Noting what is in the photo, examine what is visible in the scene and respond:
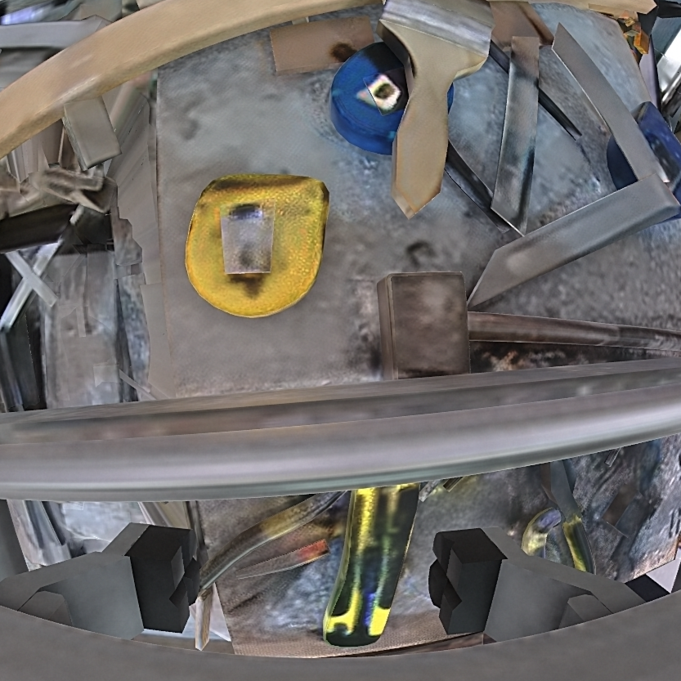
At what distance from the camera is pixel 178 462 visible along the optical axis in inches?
4.09

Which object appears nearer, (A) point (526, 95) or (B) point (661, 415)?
(B) point (661, 415)

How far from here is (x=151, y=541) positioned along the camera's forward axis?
0.218ft

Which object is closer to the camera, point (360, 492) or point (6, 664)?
point (6, 664)

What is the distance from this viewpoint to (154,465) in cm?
10.3

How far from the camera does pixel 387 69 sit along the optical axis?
20.1cm

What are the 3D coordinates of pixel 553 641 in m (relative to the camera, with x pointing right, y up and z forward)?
(0.024, -0.031, 0.031)

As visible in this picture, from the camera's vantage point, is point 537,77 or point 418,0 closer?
point 418,0

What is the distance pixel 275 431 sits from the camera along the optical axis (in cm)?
11.3

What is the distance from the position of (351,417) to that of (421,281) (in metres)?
0.087

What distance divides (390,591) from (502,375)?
0.148m

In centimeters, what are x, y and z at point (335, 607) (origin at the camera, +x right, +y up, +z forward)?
(-0.1, -16.2, 21.3)

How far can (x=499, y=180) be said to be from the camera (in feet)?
0.715

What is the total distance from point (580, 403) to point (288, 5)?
26.5 centimetres

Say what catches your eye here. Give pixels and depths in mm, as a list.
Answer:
- hammer [433,344]: 200 mm
- long grey metal bar [152,432]: 139 mm
- utility knife [361,611]: 215 mm

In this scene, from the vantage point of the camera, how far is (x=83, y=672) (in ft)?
0.074

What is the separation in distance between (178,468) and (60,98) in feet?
0.802

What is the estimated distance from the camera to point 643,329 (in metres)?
0.228
